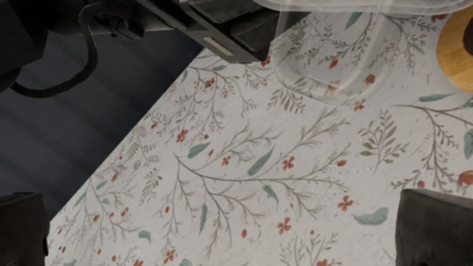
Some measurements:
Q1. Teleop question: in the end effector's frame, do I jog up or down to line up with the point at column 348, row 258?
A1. Down.

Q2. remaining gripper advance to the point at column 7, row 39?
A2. Roughly 216 mm.

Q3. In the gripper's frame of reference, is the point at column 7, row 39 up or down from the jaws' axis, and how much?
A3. Down 15 mm.

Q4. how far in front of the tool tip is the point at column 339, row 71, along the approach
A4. Roughly 399 mm.

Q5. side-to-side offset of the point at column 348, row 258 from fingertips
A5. Right 77 mm.

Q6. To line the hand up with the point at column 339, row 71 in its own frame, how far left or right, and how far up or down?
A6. Right 96 mm, down 83 mm.

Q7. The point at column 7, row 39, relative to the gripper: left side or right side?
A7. Left.

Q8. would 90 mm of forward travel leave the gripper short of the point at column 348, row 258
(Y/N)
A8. Y.

